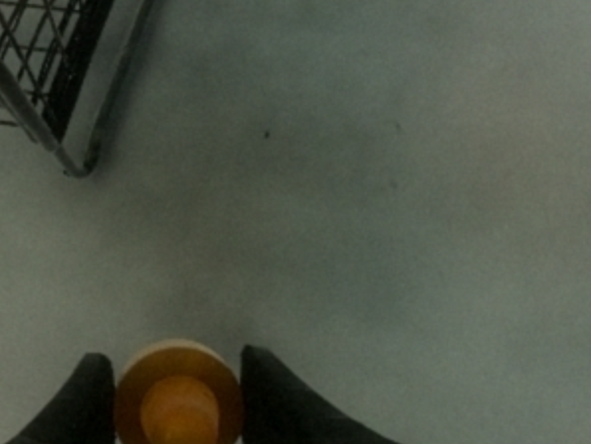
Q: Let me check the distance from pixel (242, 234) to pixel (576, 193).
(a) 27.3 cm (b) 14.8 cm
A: (b)
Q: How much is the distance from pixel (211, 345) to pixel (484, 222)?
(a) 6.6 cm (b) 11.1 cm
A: (b)
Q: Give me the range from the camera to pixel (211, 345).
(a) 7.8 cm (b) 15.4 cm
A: (b)
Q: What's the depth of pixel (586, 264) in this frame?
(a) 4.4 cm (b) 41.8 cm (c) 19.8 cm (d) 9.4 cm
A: (c)
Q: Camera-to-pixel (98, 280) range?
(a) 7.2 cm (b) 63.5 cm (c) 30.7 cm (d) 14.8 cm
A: (d)
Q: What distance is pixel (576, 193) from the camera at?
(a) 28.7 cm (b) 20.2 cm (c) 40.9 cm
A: (b)
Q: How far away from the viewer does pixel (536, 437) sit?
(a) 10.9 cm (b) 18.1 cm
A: (b)
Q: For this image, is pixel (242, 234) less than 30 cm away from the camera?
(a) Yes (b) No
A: (a)
